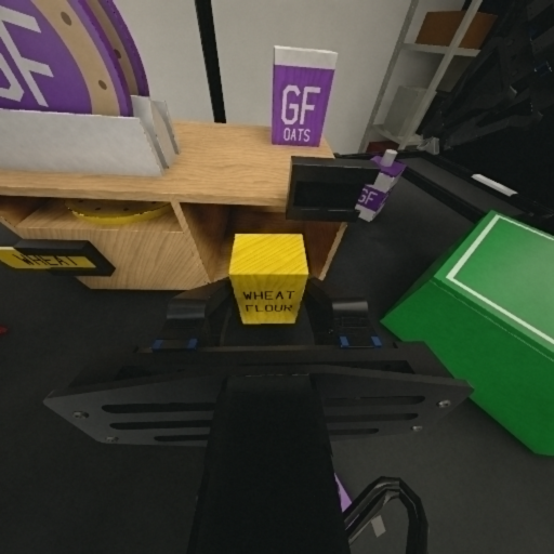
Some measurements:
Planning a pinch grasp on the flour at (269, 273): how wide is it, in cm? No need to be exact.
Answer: 5
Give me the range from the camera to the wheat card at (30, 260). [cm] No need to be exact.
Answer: 17
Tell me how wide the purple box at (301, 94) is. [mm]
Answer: 52
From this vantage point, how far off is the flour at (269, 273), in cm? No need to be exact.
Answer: 11
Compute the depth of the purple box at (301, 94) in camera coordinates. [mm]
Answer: 169
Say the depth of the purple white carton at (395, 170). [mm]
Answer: 282
